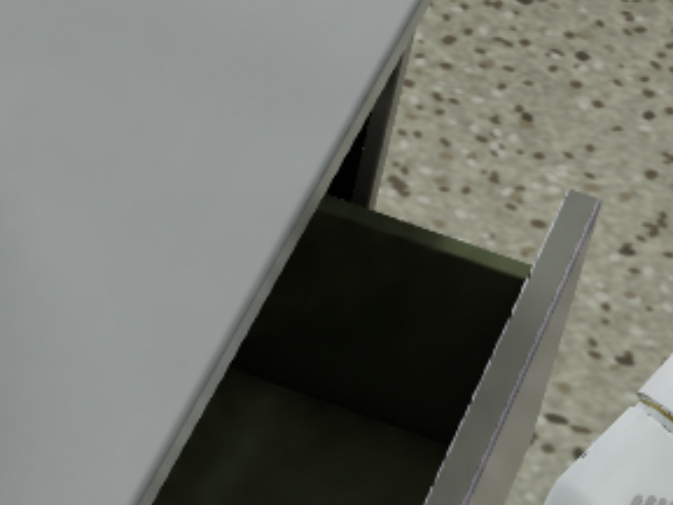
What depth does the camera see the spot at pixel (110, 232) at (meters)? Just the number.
1.12
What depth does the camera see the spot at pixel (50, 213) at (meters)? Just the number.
1.13
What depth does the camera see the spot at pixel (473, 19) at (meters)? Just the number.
2.76
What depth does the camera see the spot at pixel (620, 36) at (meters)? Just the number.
2.78
